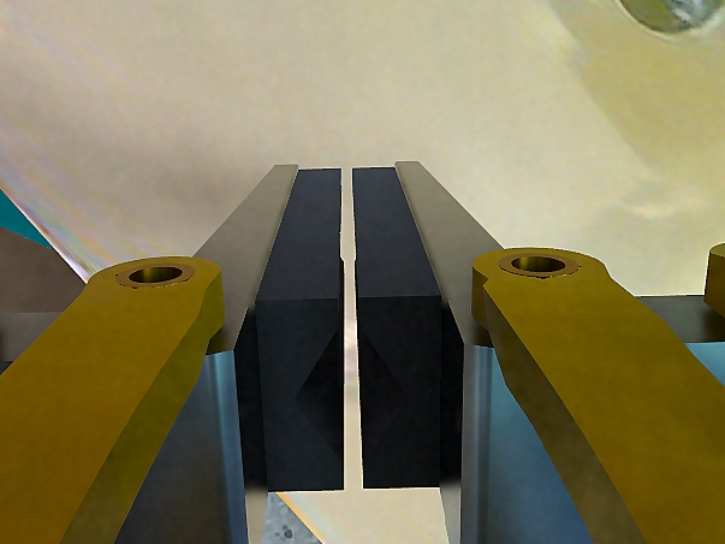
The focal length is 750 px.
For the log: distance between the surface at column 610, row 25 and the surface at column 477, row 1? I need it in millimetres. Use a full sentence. The vector from the surface at column 610, row 25 to the surface at column 477, row 1 has a length of 33mm.
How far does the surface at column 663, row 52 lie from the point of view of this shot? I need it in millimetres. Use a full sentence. The surface at column 663, row 52 sits 184mm from the camera.
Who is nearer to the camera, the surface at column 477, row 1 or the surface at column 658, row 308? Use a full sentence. In this photo, of the surface at column 477, row 1 and the surface at column 658, row 308, the one closer to the camera is the surface at column 658, row 308.
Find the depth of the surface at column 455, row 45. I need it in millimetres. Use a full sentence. Along the camera's viewing axis, the surface at column 455, row 45 is 177mm out.
